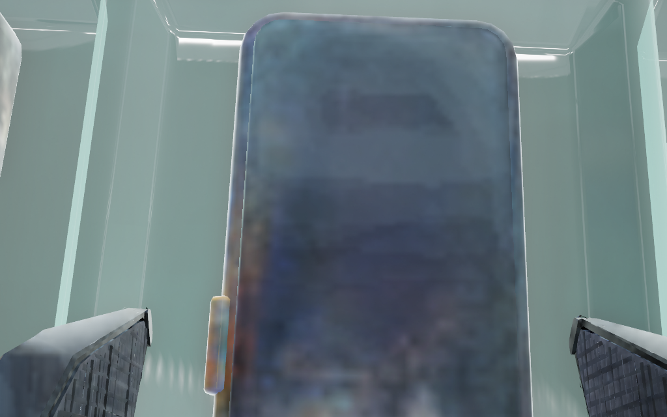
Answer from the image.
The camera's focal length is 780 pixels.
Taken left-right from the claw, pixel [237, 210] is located 2.0 cm left.
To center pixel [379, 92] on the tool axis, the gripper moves 0.2 cm right and 2.1 cm up.
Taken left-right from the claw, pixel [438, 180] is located 1.1 cm right.
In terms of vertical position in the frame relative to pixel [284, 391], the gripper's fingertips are further up.
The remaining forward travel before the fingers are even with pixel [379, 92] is 3.0 cm.
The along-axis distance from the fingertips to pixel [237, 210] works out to 1.5 cm.
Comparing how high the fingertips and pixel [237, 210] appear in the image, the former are lower.
